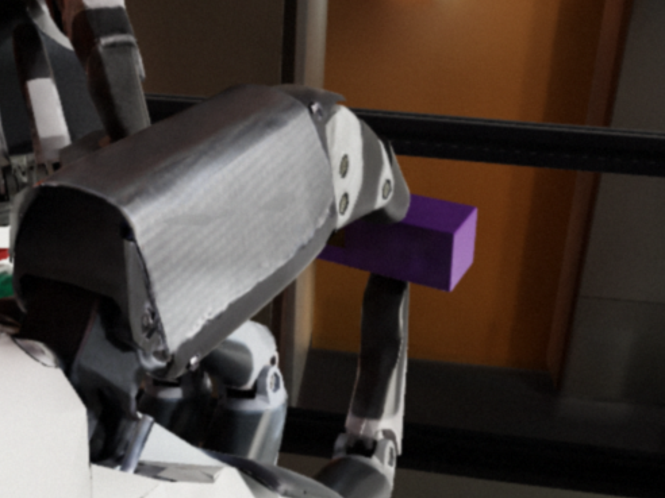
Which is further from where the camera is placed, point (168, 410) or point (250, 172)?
point (168, 410)

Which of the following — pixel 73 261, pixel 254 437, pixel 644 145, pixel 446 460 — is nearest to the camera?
pixel 73 261

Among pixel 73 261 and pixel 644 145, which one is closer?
pixel 73 261

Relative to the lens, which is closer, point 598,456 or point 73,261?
point 73,261

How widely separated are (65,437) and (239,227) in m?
0.037

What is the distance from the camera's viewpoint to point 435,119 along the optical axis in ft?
2.083

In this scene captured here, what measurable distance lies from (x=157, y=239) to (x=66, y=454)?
2.6 centimetres

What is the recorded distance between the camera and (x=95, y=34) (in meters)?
0.212

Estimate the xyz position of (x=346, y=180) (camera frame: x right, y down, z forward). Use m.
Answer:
(0.002, -0.012, 0.139)

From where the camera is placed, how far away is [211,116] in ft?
0.362

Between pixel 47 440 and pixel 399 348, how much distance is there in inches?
4.57

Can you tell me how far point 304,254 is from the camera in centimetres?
12.5

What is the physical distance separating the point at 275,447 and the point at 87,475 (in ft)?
0.298

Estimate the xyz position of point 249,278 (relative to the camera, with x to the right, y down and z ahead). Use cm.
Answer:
(-1.1, 0.4, 10.8)

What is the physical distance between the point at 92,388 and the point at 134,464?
11 mm

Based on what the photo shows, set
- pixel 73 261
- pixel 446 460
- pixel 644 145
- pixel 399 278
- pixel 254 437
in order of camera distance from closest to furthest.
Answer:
1. pixel 73 261
2. pixel 254 437
3. pixel 399 278
4. pixel 644 145
5. pixel 446 460

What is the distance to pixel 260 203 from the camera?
0.357 ft

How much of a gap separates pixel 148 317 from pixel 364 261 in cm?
10.1

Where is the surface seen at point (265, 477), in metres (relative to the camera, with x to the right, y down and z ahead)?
(-0.010, 0.033, 0.117)

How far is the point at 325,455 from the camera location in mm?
733

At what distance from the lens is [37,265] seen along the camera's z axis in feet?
0.299

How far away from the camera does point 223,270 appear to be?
0.102m

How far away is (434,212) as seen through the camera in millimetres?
183
